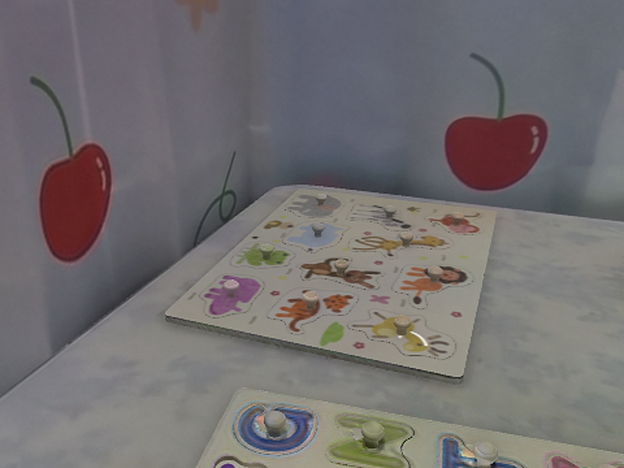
How far is the animal peg puzzle board at x=451, y=312 located from the alphabet peg puzzle board at x=424, y=441?
roughly 14.3cm
Which object, the alphabet peg puzzle board at x=424, y=441 or the animal peg puzzle board at x=451, y=312, has more distance to the camera?
The animal peg puzzle board sits farther back.
Between the point at x=355, y=321 and the point at x=432, y=222, how much farther out is the latter?
Depth difference is 17.4cm.
How far back from the lens is the point at x=564, y=380?
I'd say 39.6cm.
